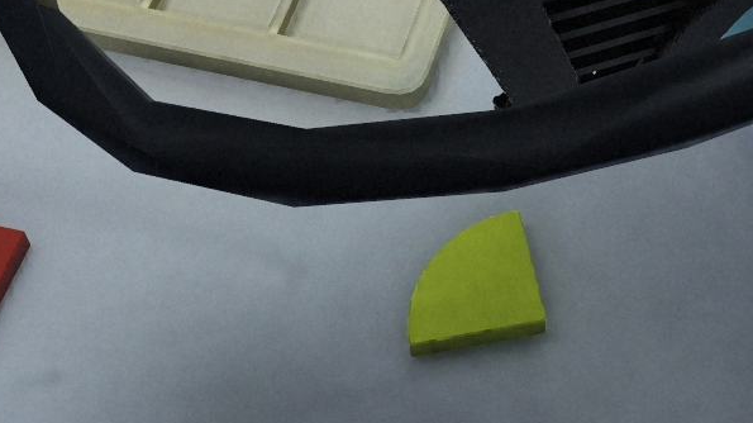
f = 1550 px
(1) Wider than 1 cm? I mean the yellow quarter circle tile at pixel [500, 281]. Return a boolean.
Solution: True
(2) Estimate depth: the yellow quarter circle tile at pixel [500, 281]. Use a full sentence.
Solution: Looking through the camera, the yellow quarter circle tile at pixel [500, 281] is about 29.2 cm away.
